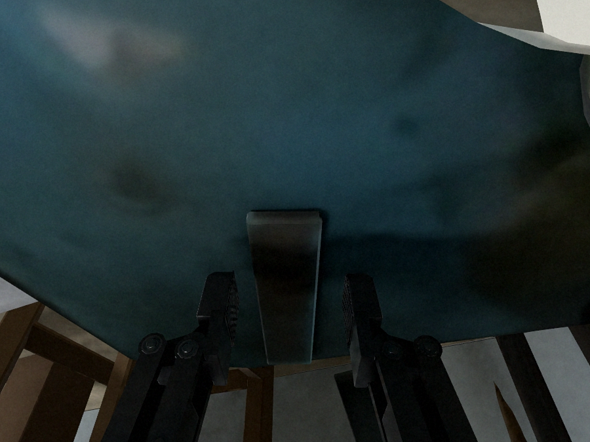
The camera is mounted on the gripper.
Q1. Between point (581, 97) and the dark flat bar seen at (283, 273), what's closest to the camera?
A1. point (581, 97)

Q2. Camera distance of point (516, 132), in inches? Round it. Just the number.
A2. 4

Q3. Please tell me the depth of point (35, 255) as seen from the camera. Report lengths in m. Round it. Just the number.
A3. 0.15

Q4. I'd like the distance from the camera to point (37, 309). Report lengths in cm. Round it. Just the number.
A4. 59

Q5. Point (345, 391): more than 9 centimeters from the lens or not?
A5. Yes

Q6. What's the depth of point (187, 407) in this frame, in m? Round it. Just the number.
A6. 0.09

